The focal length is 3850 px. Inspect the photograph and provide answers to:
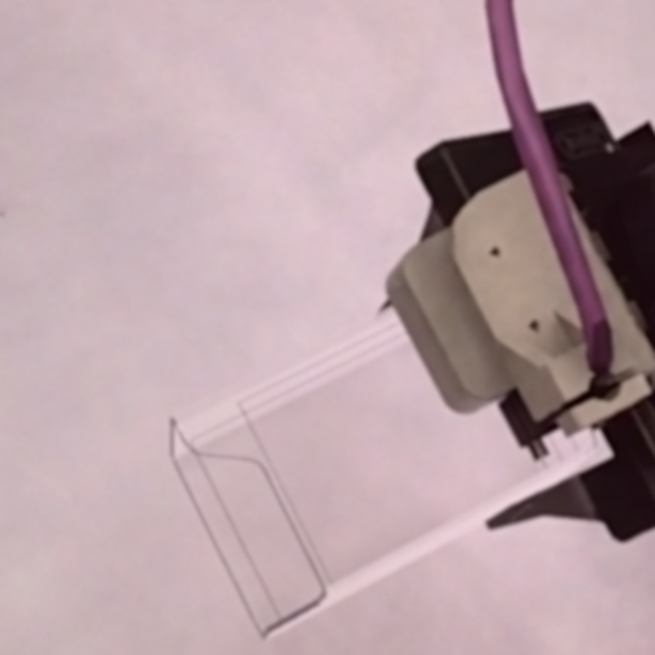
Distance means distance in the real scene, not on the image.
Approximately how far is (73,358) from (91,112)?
105 millimetres

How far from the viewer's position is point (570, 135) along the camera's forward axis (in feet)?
3.410

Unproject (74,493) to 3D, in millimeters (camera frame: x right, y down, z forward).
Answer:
(-79, 52, 1203)

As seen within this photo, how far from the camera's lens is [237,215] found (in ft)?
4.168

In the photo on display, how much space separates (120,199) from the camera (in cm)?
127.6

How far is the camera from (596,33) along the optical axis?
51.83 inches

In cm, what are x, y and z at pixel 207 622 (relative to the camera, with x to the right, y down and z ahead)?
(-3.6, 9.0, 117.2)

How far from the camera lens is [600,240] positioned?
978 millimetres

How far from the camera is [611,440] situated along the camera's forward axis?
3.179 feet

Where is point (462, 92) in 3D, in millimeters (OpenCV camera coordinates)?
(46, -79, 1301)

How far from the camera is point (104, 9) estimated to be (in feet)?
4.359

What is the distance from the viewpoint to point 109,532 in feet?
3.915

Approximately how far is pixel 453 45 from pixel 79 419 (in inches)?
7.82

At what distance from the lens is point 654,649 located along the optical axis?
116.2cm
